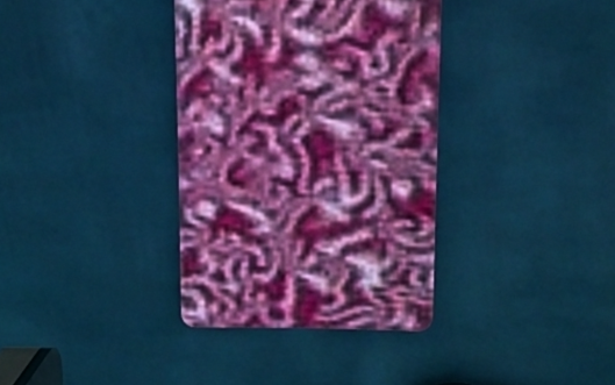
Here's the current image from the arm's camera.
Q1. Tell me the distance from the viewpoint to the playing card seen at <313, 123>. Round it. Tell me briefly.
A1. In camera coordinates, the playing card seen at <313, 123> has a depth of 0.24 m.

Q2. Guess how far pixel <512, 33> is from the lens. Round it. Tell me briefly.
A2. Pixel <512, 33> is at a depth of 0.23 m.

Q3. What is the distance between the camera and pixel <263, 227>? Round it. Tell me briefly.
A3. Pixel <263, 227> appears at a camera distance of 0.24 m.

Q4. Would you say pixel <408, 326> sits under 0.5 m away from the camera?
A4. Yes.

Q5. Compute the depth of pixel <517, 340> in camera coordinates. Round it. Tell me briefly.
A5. Looking through the camera, pixel <517, 340> is about 0.25 m away.

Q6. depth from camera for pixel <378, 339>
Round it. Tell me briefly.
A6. Along the camera's viewing axis, pixel <378, 339> is 0.25 m out.

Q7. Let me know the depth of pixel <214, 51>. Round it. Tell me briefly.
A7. Pixel <214, 51> is at a depth of 0.23 m.

